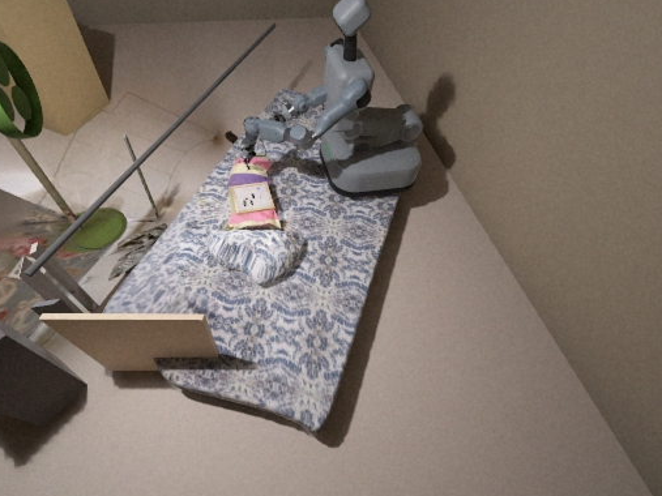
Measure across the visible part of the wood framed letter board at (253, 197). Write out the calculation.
True size ≈ 23.3 cm
Edge pixels: (233, 200), (271, 195)
Size in pixels = √((271 − 233)² + (200 − 195)²) = 38 px
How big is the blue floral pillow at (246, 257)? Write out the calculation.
True size ≈ 48.6 cm
Edge pixels: (212, 257), (298, 257)
Size in pixels = 298 − 212 = 86 px
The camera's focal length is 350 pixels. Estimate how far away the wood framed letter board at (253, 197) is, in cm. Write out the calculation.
Depth = focal length × true size ÷ size in pixels = 350 × 23.3 ÷ 38 = 214.6 cm
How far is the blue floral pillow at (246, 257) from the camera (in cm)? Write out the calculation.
Depth = focal length × true size ÷ size in pixels = 350 × 48.6 ÷ 86 = 197.8 cm
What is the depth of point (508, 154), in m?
2.223
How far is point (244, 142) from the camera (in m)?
2.005
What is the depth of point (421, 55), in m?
2.982
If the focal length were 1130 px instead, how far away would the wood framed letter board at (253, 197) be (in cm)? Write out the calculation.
Depth = focal length × true size ÷ size in pixels = 1130 × 23.3 ÷ 38 = 692.9 cm
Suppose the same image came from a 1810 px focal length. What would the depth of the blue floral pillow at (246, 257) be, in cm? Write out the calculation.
Depth = focal length × true size ÷ size in pixels = 1810 × 48.6 ÷ 86 = 1022.9 cm
